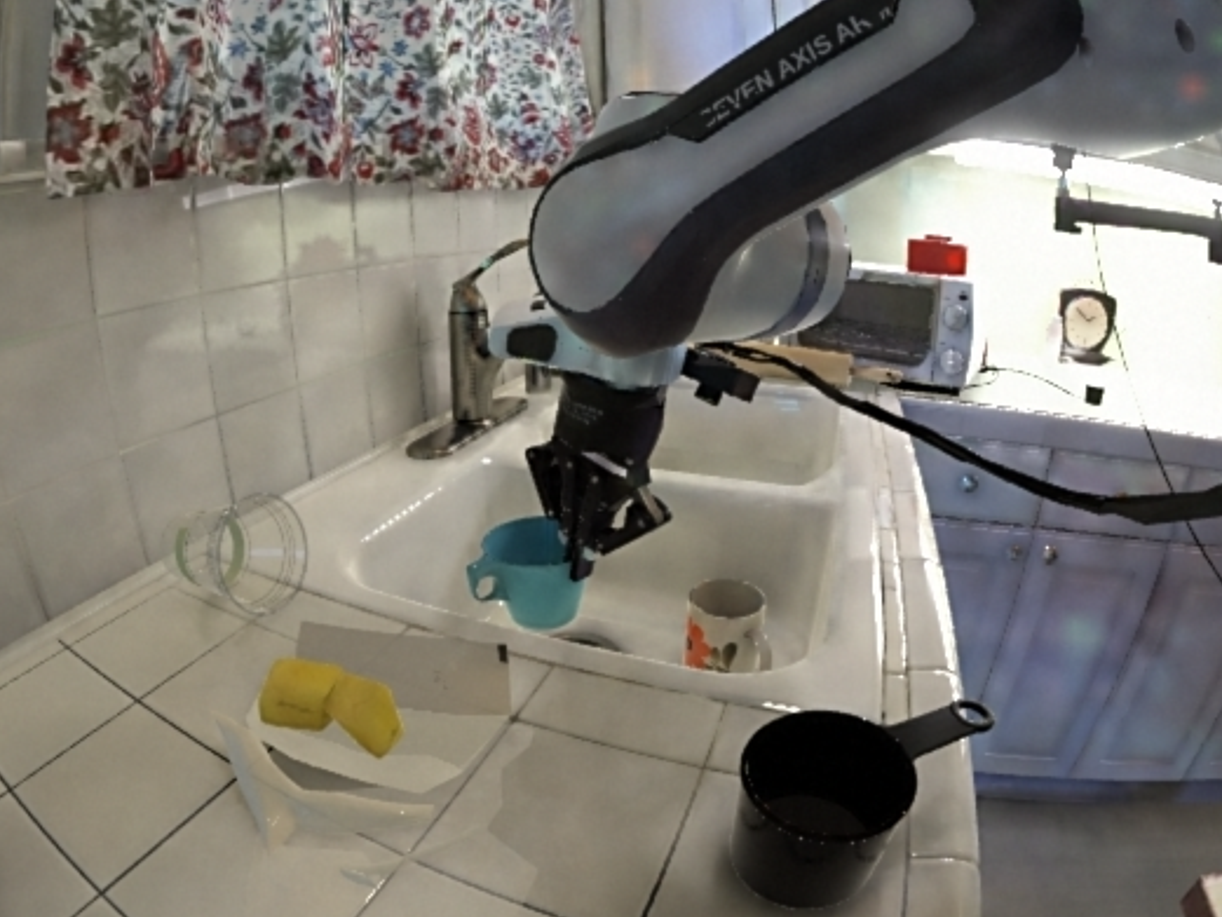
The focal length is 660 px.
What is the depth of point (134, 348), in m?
0.466
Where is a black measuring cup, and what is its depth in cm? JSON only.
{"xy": [808, 845], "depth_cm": 20.4}
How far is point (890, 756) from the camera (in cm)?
24.3
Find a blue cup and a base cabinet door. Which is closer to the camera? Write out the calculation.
Blue cup: at (505, 557), depth: about 57.7 cm
Base cabinet door: at (1044, 664), depth: about 100.5 cm
Compare the depths: 57.7 < 100.5
Closer: blue cup
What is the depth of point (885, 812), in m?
0.238
